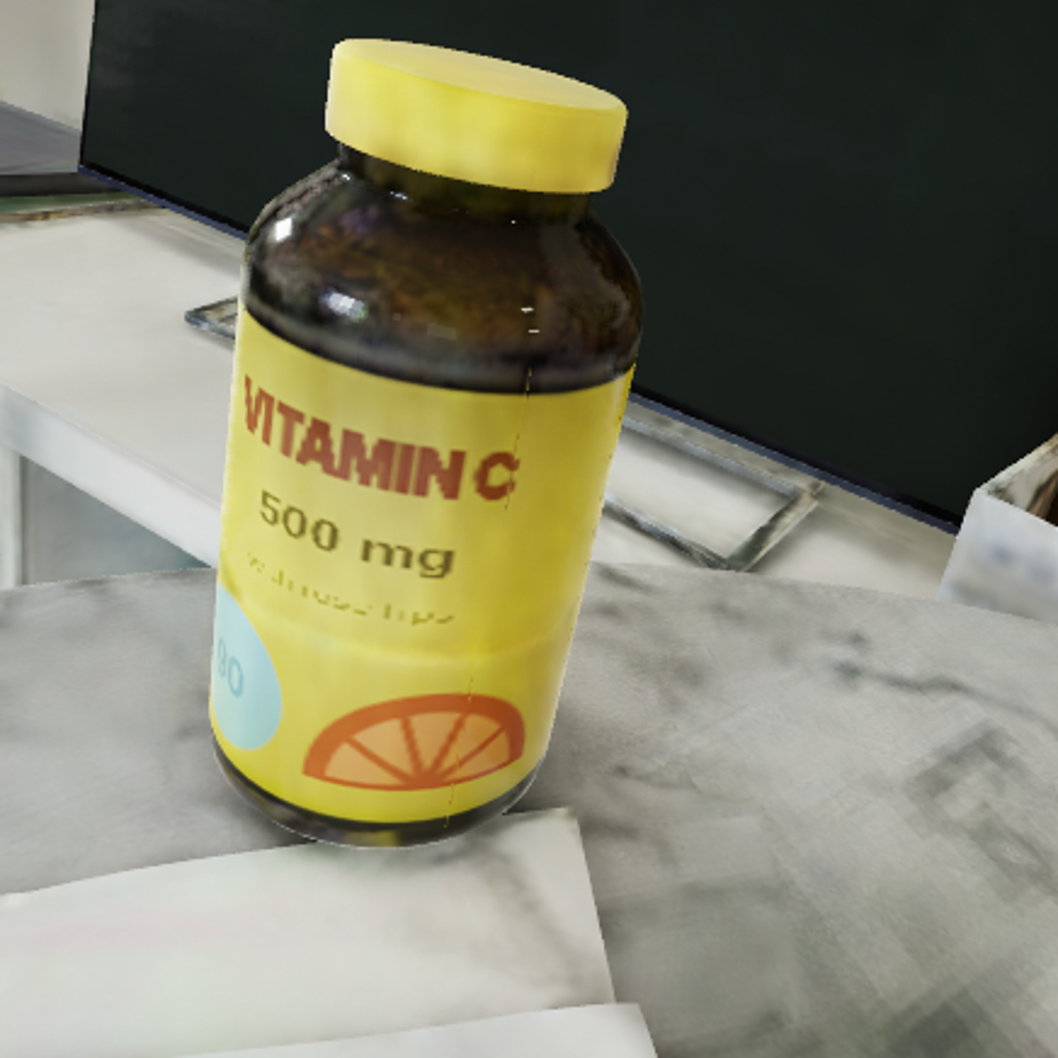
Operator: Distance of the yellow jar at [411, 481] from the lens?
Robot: I'd say 7.7 in.
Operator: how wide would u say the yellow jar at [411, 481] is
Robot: Approximately 2.9 in.
